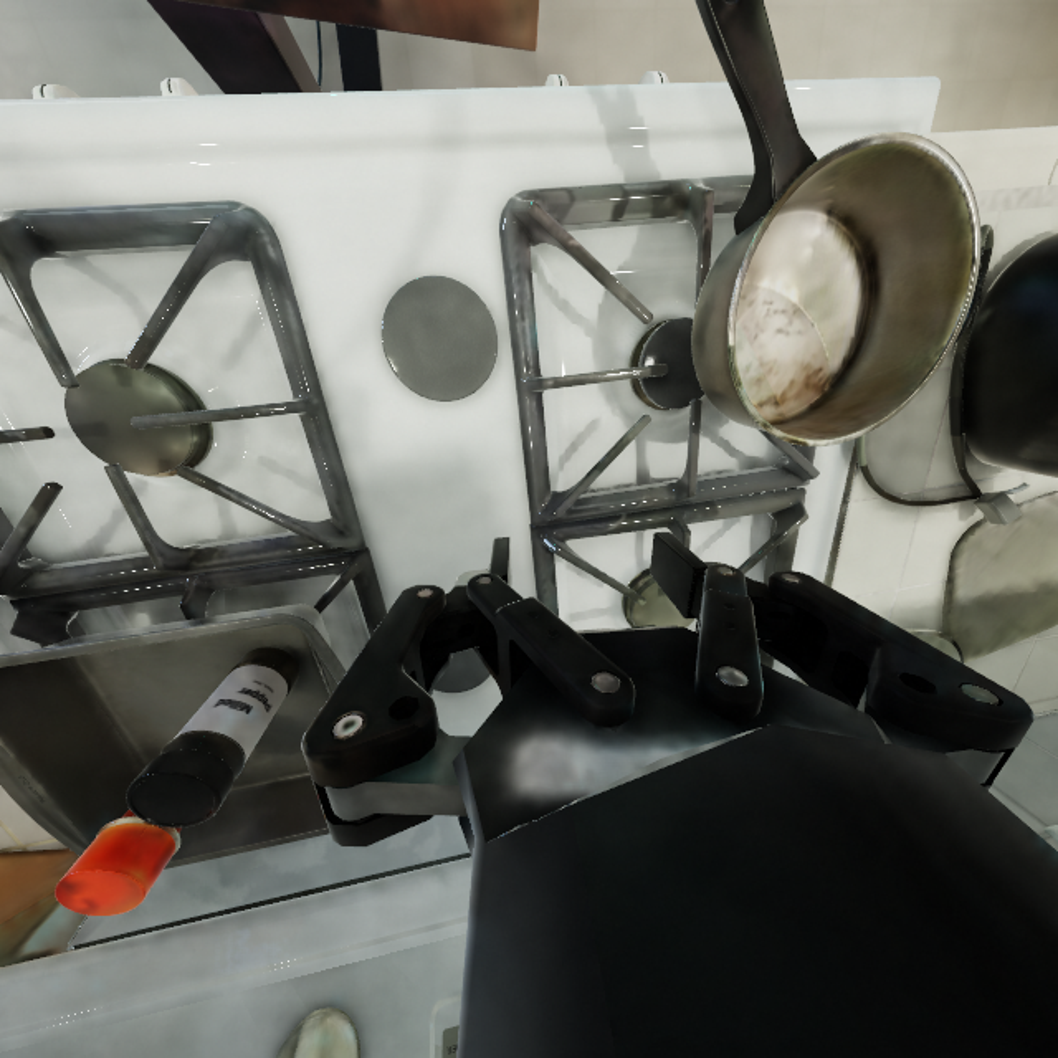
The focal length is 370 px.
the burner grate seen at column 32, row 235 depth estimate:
20.8cm.
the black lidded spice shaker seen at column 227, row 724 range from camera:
22.9cm.
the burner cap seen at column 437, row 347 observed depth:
25.8cm.
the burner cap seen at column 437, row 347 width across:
8.0cm.
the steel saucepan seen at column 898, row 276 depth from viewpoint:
24.9cm.
